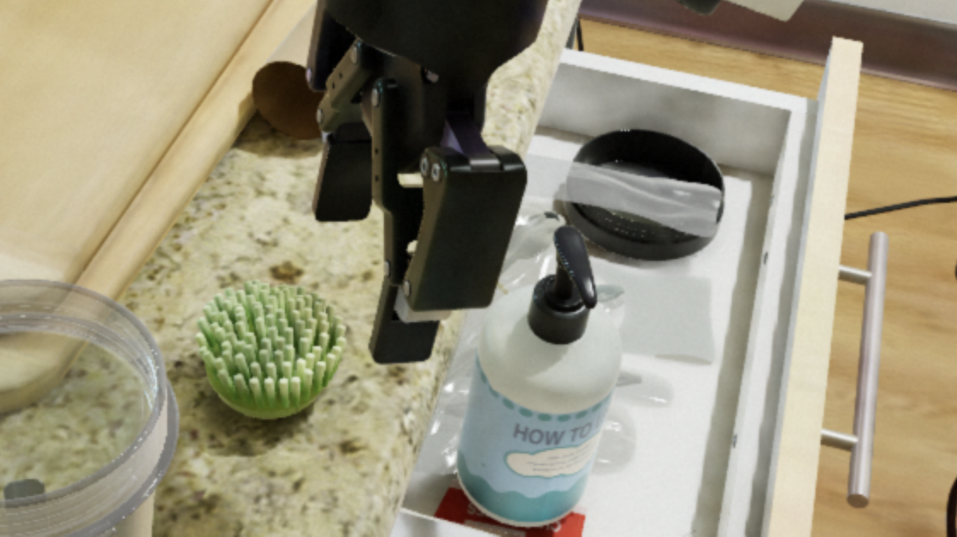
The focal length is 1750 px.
How far is the green scrub brush at 251,362 from the plastic wrapper at 560,181?
a. 72.9 centimetres
b. 35.0 centimetres
c. 315.6 centimetres
d. 151.6 centimetres
b
How far is the red packet at 449,507 from the soap bottle at 560,404?
a. 11.6 centimetres
b. 7.3 centimetres
a
Please work out how wide the green scrub brush at 251,362 is.
a. 23.9 centimetres
b. 12.2 centimetres
c. 3.1 centimetres
d. 6.2 centimetres
d
which is deeper the green scrub brush at 251,362 or the plastic wrapper at 560,181
a. the plastic wrapper
b. the green scrub brush
a
